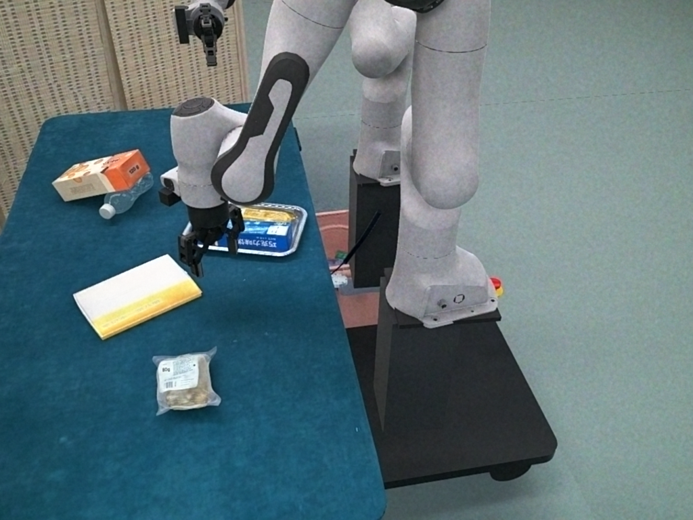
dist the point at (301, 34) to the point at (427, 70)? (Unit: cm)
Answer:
20 centimetres
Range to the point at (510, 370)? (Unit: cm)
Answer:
197 centimetres
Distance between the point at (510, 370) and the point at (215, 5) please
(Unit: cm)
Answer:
133 centimetres
